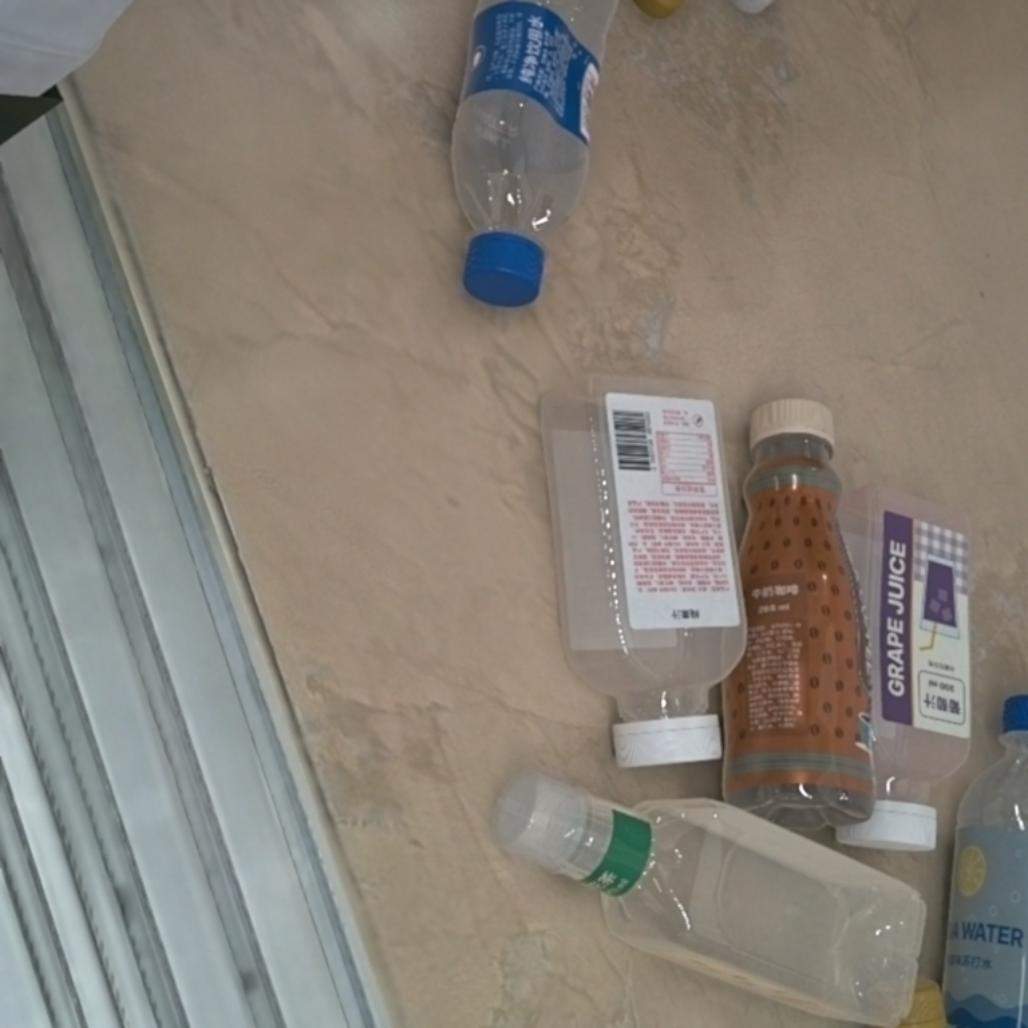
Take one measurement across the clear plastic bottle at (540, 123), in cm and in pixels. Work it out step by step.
Real span ≈ 5.5 cm
Endpoints: (458, 109), (588, 132)
Span in the image = √((588 - 458)² + (132 - 109)²) = 132 px
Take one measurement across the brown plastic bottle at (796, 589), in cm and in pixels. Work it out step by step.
Real span ≈ 16.7 cm
Endpoints: (794, 425), (799, 828)
Span in the image = √((799 - 794)² + (828 - 425)²) = 403 px
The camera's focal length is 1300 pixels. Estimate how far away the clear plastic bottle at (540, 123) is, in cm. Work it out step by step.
Distance = focal length · real span / span in the image = 1300 · 5.5 / 132 = 54.2 cm
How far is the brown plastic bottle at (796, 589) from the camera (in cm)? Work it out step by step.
Distance = focal length · real span / span in the image = 1300 · 16.7 / 403 = 53.9 cm
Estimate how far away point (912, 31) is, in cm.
70.7
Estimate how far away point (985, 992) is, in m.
0.54
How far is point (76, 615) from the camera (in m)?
0.43
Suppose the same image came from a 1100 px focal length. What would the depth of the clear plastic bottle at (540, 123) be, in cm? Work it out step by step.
Distance = focal length · real span / span in the image = 1100 · 5.5 / 132 = 45.8 cm
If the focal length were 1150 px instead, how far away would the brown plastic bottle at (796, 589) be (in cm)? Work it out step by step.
Distance = focal length · real span / span in the image = 1150 · 16.7 / 403 = 47.7 cm
